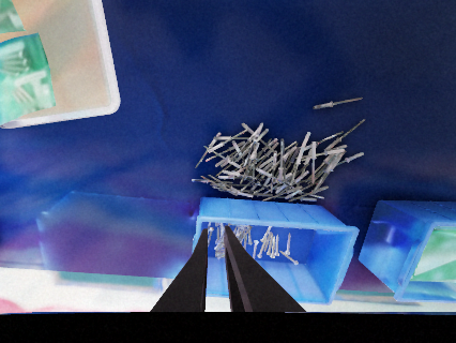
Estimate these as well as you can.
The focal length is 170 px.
> What's the horizontal offset of the blue bin located at <388, 235> from the tool tip in this view?
A: left 19.0 centimetres B: right 19.0 centimetres
B
> Need the left-right offset of the surface at <239, 143> wrt the fingertips.
A: left 2.8 centimetres B: right 2.8 centimetres
B
> Up or down, and how much, to bring the fingers in line with the blue bin located at <388, 235> in the wrist camera picture?
A: up 4.8 centimetres B: down 4.8 centimetres
B
> If the hand keeps moving straight where it points, how far until the fingertips are level with the blue bin located at <388, 235>?
A: 8.9 centimetres B: 4.1 centimetres
B
